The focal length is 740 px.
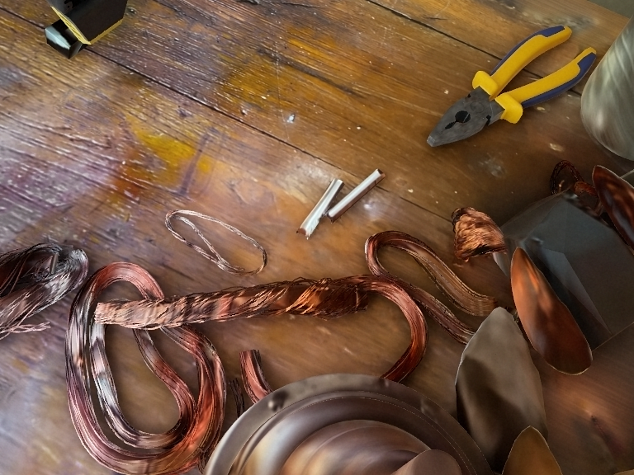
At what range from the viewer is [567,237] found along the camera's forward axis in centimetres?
55.3

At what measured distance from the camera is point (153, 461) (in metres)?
0.480

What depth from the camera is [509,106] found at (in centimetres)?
65.7

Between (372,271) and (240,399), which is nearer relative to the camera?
(240,399)

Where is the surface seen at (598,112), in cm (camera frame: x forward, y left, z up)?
(65.6, -24.9, 11.0)

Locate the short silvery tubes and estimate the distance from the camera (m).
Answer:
[341,207], 0.602 m

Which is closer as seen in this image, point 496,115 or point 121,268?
point 121,268

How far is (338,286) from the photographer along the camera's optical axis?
552 millimetres

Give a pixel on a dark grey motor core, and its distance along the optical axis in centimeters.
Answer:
(558, 287), 54.7 centimeters

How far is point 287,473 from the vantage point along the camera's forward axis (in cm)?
42.1

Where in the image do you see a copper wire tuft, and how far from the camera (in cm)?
(21,261), 51.5 cm

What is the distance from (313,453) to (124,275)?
21.1 centimetres

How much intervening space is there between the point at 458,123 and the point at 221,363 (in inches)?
11.50

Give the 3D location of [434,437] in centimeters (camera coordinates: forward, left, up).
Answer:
(46.7, -7.4, -12.6)

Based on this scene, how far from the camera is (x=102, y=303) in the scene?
1.669 ft

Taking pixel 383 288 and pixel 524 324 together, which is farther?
pixel 383 288

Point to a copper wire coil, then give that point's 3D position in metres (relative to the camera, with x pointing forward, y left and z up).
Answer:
(465, 302), at (0.569, -0.113, -0.050)

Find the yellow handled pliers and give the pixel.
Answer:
(473, 112)

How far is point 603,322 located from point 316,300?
20.2 cm

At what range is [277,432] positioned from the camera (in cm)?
45.9

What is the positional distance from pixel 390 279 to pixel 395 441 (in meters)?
0.205

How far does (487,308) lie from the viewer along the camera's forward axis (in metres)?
0.571
